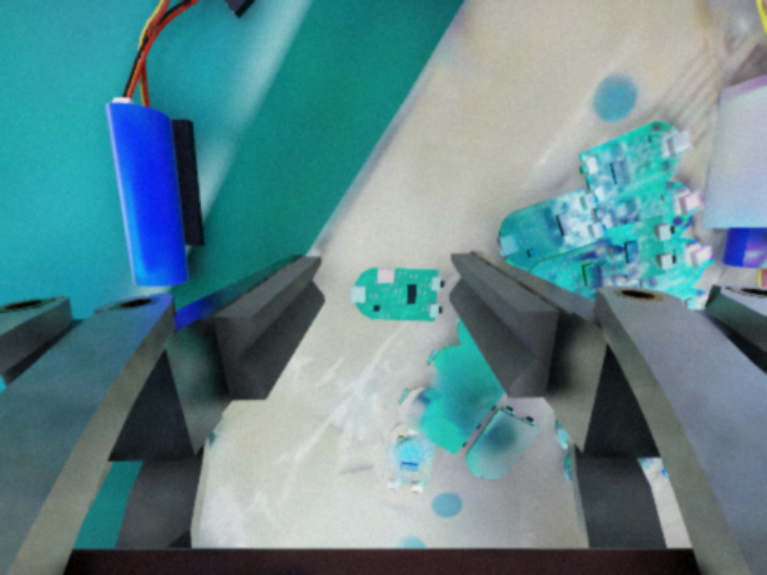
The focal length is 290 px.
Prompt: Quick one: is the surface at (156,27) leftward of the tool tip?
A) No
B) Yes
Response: B)

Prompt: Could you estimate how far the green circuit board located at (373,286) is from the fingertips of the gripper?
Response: 1.2 cm

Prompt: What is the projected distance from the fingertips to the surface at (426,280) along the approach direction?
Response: 0.8 cm

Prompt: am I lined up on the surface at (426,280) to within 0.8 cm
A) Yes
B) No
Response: B)

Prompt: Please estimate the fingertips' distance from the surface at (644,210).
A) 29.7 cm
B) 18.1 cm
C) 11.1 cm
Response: C)

